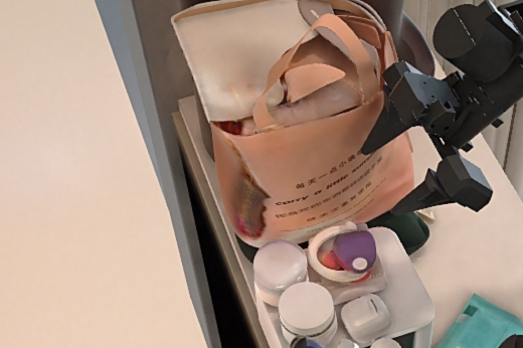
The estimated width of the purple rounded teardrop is 0.08 meters.
